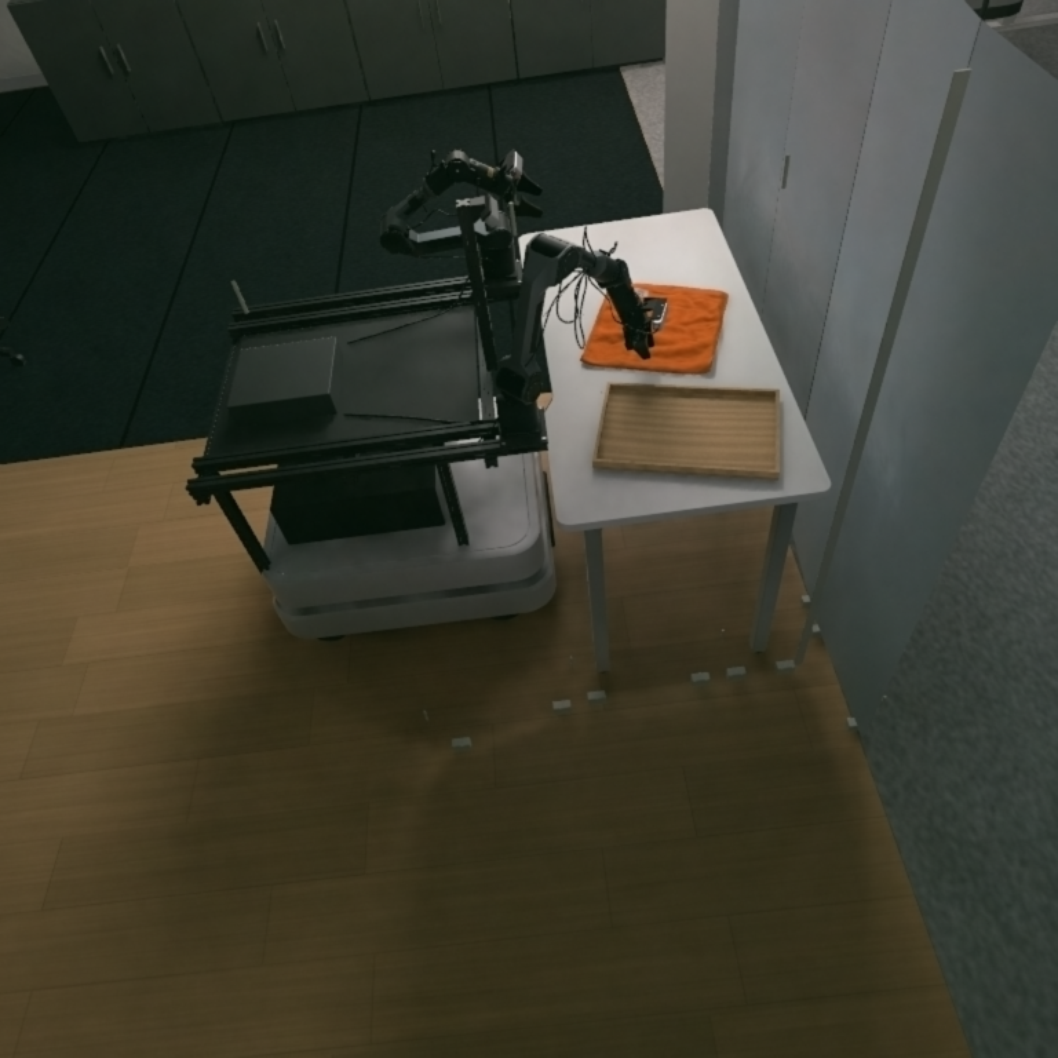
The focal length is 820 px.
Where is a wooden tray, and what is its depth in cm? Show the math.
Location: (752, 474)
Opposite edges: (595, 462), (775, 473)
Size in pixels = sqrt((775 - 595)**2 + (473 - 462)**2) = 180 px
Actual size ~ 39.4 cm
Distance = focal length * actual size / size in pixels = 820 * 39.4 / 180 = 179.5 cm
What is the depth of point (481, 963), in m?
1.939
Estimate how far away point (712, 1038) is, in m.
1.795
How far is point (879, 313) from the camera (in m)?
1.702
